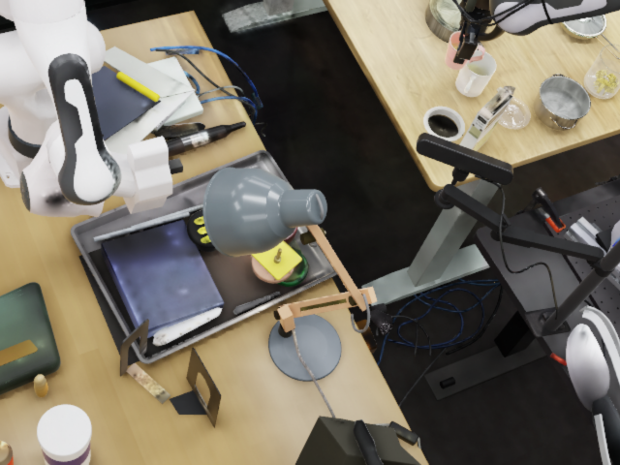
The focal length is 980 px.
Query: Which is closer: the navy rectangular slab @ (158, 281), the desk lamp @ (234, 194)?
Result: desk lamp
Query: Can you measure the silver metal container @ (557, 101) to the yellow marker @ (139, 88) in meters? Leave out the unit.
Result: 0.95
Query: Can you tell if the spot at pixel (360, 266) is more than 4 m away from the camera? Yes or no?
Result: No
